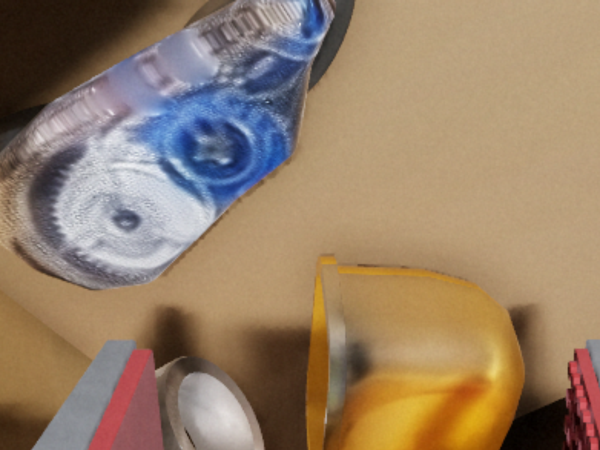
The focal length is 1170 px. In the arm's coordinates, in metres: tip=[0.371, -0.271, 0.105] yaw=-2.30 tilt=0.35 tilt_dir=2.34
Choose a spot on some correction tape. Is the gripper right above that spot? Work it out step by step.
Correction tape: pixel (75, 180)
Going straight down, the gripper lands at: (380, 119)
Offset right in the image ≈ -0.059 m
Offset up in the image ≈ 0.005 m (as if seen from straight overhead; perspective puts the point's pixel below the landing spot)
Image right, in the arm's axes = (cos(yaw), sin(yaw)) = (cos(-2.30), sin(-2.30)) = (-0.666, -0.746)
Image up, in the arm's axes = (-sin(yaw), cos(yaw)) = (0.746, -0.666)
Move = offset right * image right + offset up * image up = -0.059 * (-0.666, -0.746) + 0.005 * (0.746, -0.666) = (0.043, 0.041) m
New position = tip + move = (0.371, -0.271) + (0.043, 0.041) = (0.414, -0.230) m
Length of the move = sqrt(0.043^2 + 0.041^2) = 0.059 m
Lined up (within 0.02 m)? 0.059 >= 0.02, so no
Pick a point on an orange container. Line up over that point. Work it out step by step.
Orange container: pixel (392, 358)
Going straight down, the gripper lands at: (380, 119)
Offset right in the image ≈ 0.004 m
Offset up in the image ≈ -0.038 m
Image right, in the arm's axes = (cos(yaw), sin(yaw)) = (cos(-2.30), sin(-2.30)) = (-0.666, -0.746)
Image up, in the arm's axes = (-sin(yaw), cos(yaw)) = (0.746, -0.666)
Move = offset right * image right + offset up * image up = 0.004 * (-0.666, -0.746) + (-0.038) * (0.746, -0.666) = (-0.031, 0.022) m
New position = tip + move = (0.371, -0.271) + (-0.031, 0.022) = (0.340, -0.249) m
Length of the move = sqrt((-0.031)^2 + 0.022^2) = 0.038 m
Lined up before moving (within 0.02 m)? 0.038 >= 0.02, so no
